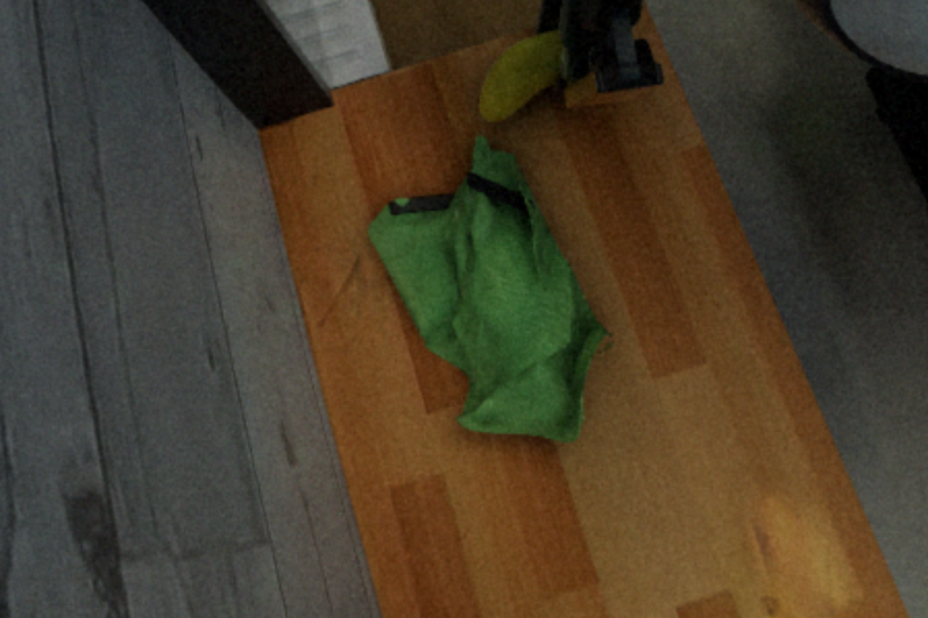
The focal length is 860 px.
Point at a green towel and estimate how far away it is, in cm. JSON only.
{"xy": [466, 261], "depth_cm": 46.2}
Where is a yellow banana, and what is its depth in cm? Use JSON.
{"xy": [532, 71], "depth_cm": 48.4}
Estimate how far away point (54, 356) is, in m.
0.223
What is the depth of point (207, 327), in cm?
33.7
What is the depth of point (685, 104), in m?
0.506
